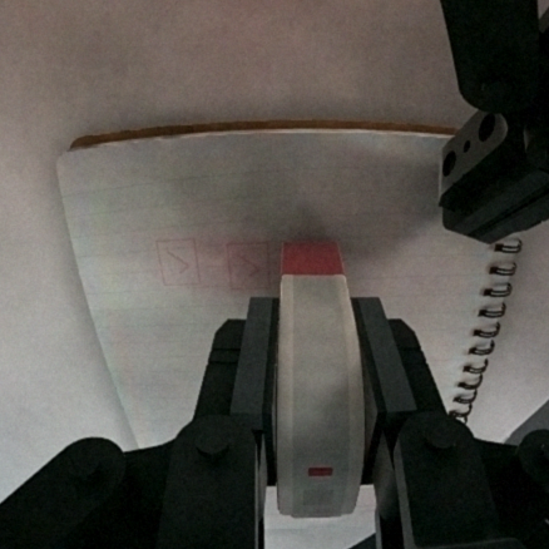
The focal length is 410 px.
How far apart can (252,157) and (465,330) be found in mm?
92

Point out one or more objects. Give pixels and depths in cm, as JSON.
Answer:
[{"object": "small curved block", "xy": [302, 395], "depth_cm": 6.9}]

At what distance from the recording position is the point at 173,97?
0.351ft

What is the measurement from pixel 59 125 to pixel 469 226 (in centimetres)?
12.2

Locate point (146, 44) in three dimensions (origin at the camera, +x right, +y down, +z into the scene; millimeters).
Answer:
(-37, -65, 99)

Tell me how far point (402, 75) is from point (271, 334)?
8.0 cm

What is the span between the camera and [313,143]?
0.343 ft

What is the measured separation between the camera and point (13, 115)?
0.109 metres

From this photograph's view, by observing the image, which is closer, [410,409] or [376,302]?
[410,409]

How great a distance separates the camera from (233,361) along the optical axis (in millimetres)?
77

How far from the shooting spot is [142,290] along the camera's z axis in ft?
0.424

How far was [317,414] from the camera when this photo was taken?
67 mm

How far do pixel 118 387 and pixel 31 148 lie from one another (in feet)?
0.318

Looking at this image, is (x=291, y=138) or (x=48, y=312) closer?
(x=291, y=138)

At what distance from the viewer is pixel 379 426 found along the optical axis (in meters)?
0.061

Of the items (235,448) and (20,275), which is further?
(20,275)

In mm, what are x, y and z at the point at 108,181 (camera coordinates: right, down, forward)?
(-49, -28, 112)

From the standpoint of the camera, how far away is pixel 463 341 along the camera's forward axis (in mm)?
134
